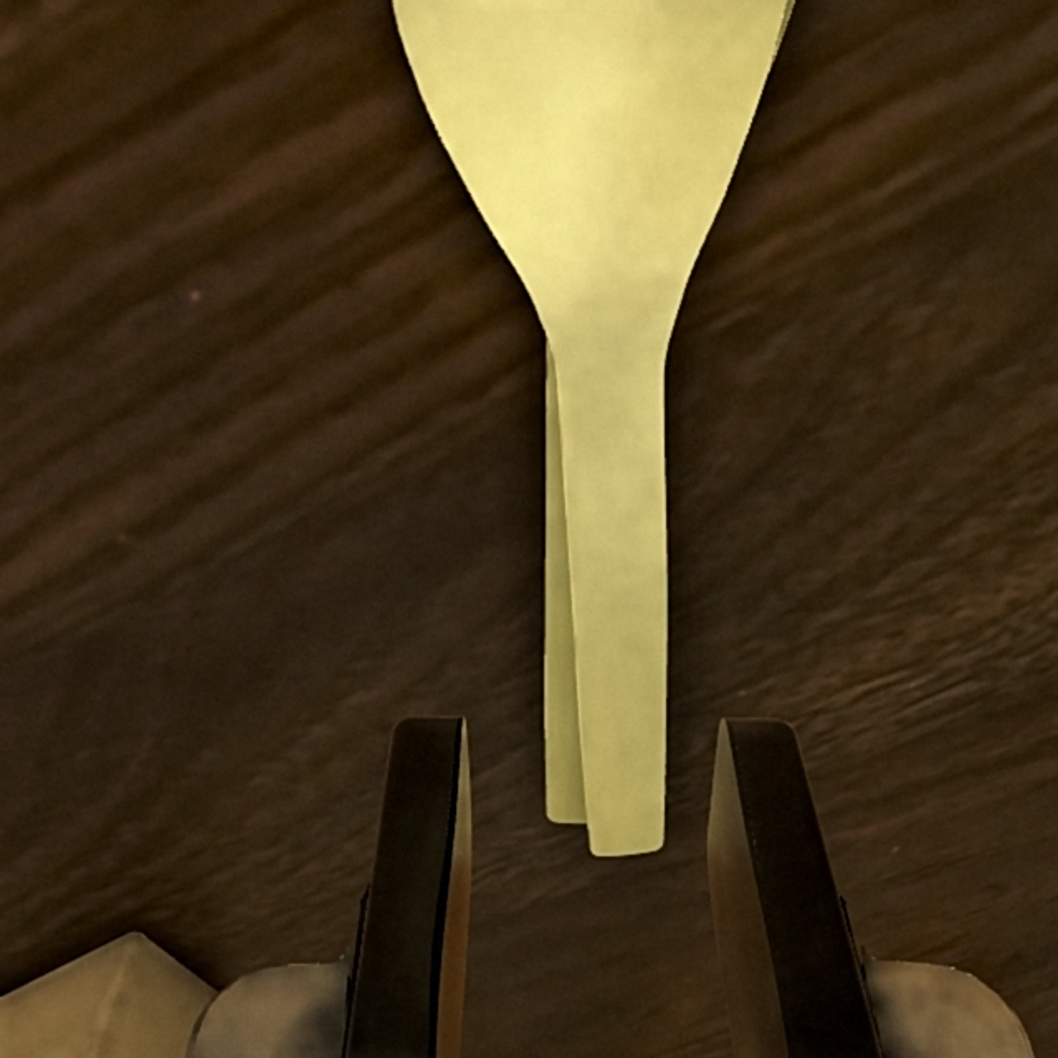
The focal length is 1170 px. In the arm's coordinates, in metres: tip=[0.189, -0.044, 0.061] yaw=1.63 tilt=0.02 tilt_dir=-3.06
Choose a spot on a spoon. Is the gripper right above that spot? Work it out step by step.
Spoon: at (622, 104)
Where the gripper would land: (577, 591)
Offset right in the picture ≈ 0.003 m
Offset up in the picture ≈ 0.058 m
Picture right, in the arm's axes = (cos(yaw), sin(yaw)) = (cos(1.63), sin(1.63)) = (-0.059, 0.998)
Picture up, in the arm's axes = (-sin(yaw), cos(yaw)) = (-0.998, -0.059)
Move = offset right × picture right + offset up × picture up = 0.003 × (-0.059, 0.998) + 0.058 × (-0.998, -0.059) = (-0.058, 0.000) m
New position = tip + move = (0.189, -0.044) + (-0.058, 0.000) = (0.131, -0.044) m
Distance to move = √((-0.058)² + 0.000²) = 0.058 m
Lined up (within 0.02 m)? 0.058 ≥ 0.02, so no
